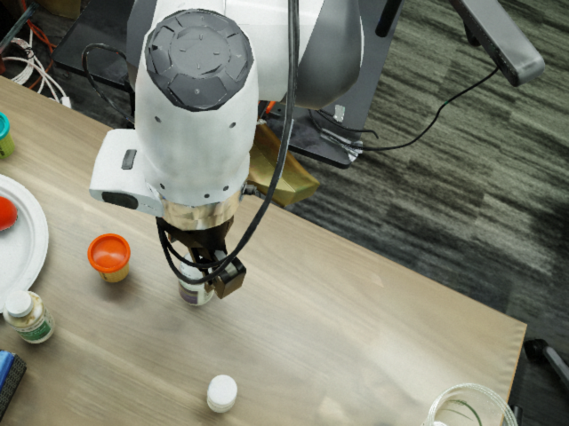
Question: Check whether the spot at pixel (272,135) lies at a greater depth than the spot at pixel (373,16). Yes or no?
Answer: no

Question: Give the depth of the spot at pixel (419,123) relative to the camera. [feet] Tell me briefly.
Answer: 7.6 feet from the camera.

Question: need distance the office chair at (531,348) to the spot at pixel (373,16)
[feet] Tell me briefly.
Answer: Looks like 4.0 feet.

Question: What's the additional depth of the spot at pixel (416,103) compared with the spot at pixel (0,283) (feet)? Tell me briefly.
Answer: Just about 5.3 feet.

